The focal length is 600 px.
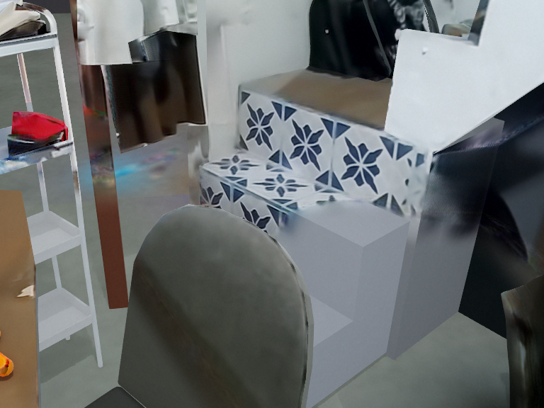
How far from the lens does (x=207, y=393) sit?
101.6cm

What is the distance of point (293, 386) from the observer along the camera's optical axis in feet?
2.967

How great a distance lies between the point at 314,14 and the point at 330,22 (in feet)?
0.217

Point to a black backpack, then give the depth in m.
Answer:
(353,37), 1.919 m

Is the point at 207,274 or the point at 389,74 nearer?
the point at 207,274

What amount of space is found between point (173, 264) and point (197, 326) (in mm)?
119

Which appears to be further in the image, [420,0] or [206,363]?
[420,0]

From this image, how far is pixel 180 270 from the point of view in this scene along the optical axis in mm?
1055

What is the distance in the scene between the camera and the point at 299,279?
91.6 cm

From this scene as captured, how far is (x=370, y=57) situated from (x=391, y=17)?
139 mm

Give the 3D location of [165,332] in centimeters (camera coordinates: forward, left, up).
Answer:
(108.0, 19.3, -23.2)

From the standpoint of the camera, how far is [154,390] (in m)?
1.099

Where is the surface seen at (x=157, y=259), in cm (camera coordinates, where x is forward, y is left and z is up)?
(109.2, 20.9, -10.2)

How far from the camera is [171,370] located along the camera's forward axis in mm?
1071

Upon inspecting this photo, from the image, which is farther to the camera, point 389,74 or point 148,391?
point 389,74

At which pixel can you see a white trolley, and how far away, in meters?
(57,317), 1.637 meters

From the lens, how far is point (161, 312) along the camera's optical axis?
108.7 cm

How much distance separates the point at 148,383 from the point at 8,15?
789mm

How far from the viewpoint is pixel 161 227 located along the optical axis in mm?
1086
